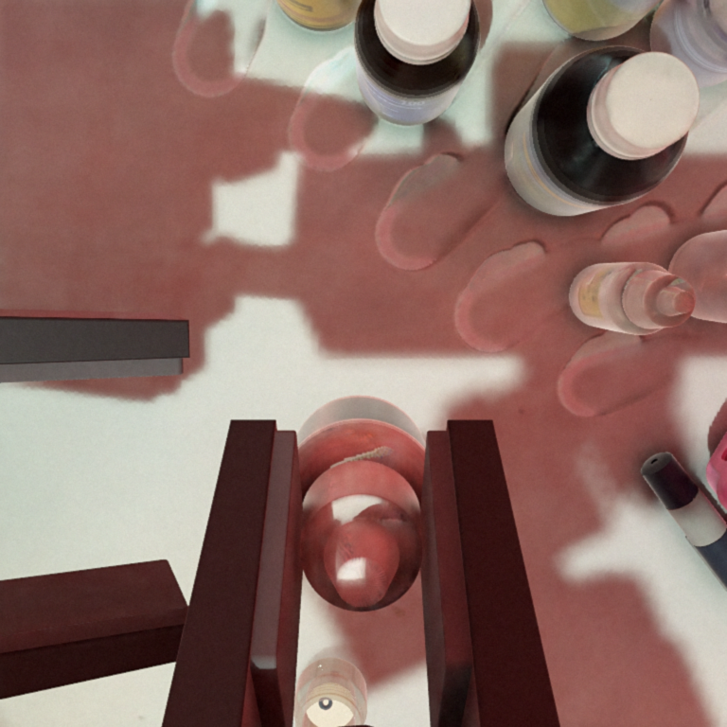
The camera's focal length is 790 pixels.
<question>Can you estimate how far the point at 79,326 is from the dark pen-like cylinder at 700,512? Use a full sentence.</question>
<answer>Measured point to point, the dark pen-like cylinder at 700,512 and the point at 79,326 are 0.269 meters apart.</answer>
<question>The dark pen-like cylinder at 700,512 vs the point at 465,711, which is nearer the lens? Use a full sentence.</question>
<answer>Depth-wise, of the dark pen-like cylinder at 700,512 and the point at 465,711, the nearer is the point at 465,711.</answer>
<question>Along the viewing direction, how far away is the point at 79,326? Use a full sentence.</question>
<answer>From the look of it, the point at 79,326 is 0.131 meters from the camera.</answer>
